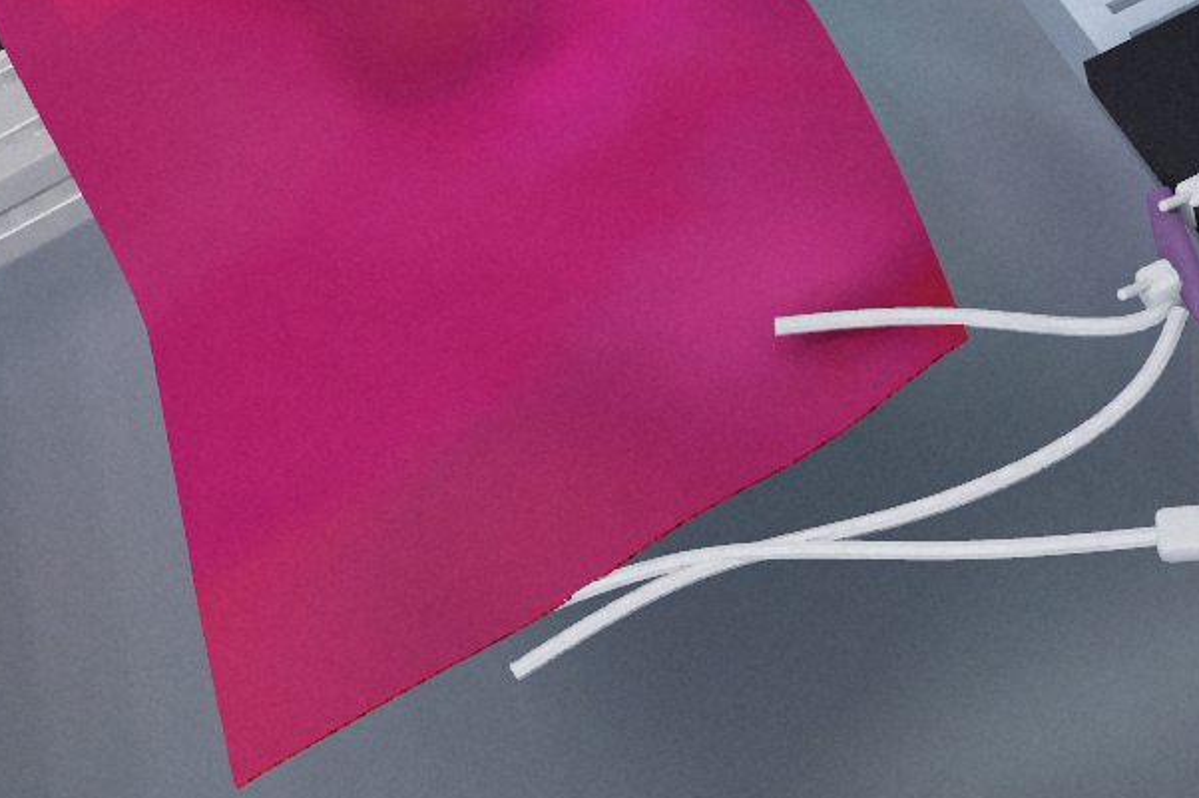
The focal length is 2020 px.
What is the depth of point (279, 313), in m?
0.492
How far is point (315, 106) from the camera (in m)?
0.510
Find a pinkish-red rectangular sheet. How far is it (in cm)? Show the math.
Pixel: (532, 136)
Edges: (155, 367), (881, 134)
Apparent size = √((881 - 155)² + (367 - 134)²) = 762 px
Actual size ≈ 18.4 cm
Depth = focal length · actual size / apparent size = 2020 · 18.4 / 762 = 48.8 cm
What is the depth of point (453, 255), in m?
0.480
